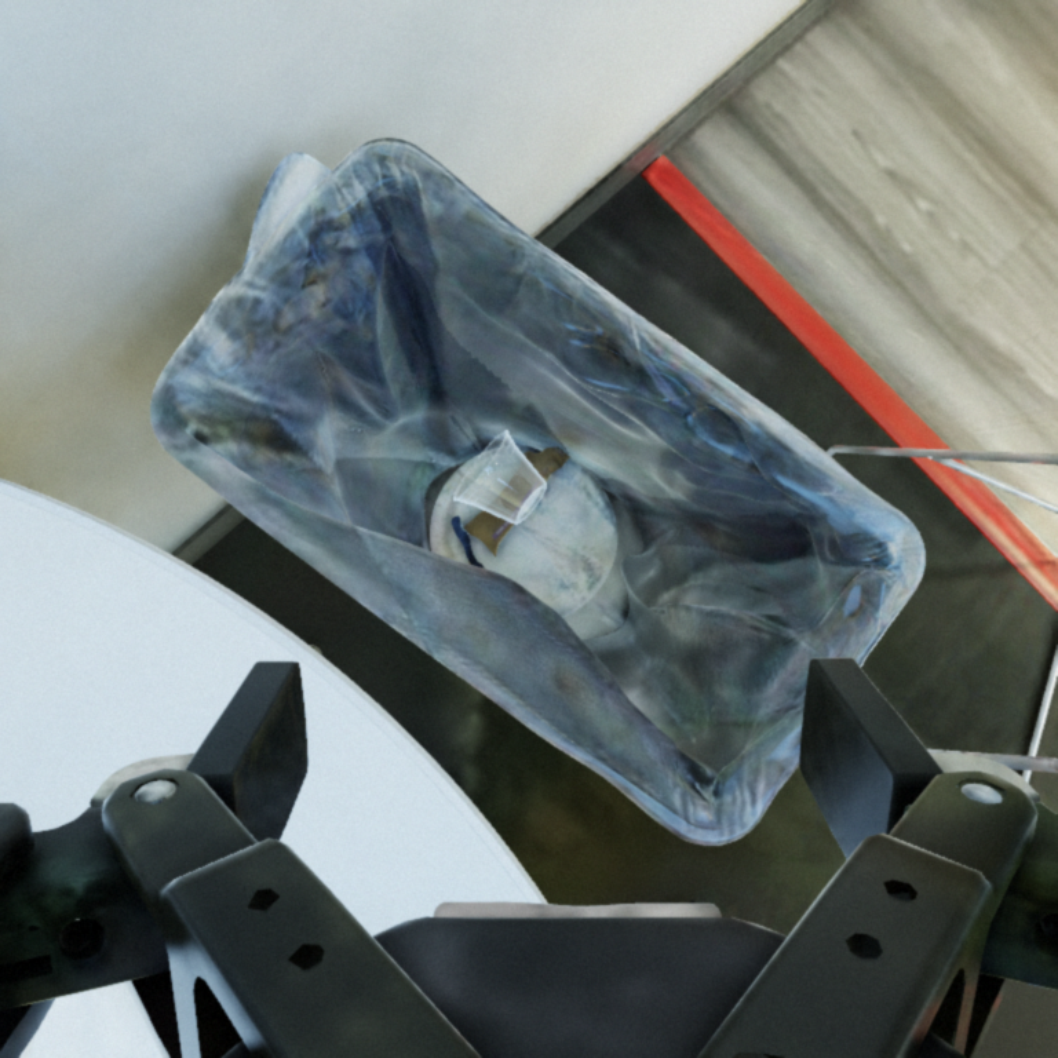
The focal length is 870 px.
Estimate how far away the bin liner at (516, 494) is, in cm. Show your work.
Real size ≈ 28.0 cm
Edges: (409, 639), (647, 320)
Size in pixels = √((647 − 409)² + (639 − 320)²) = 398 px
Depth = focal length × real size ÷ size in pixels = 870 × 28.0 ÷ 398 = 61.2 cm
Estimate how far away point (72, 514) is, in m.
0.291
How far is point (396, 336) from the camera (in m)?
0.767
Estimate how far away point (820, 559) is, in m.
0.674
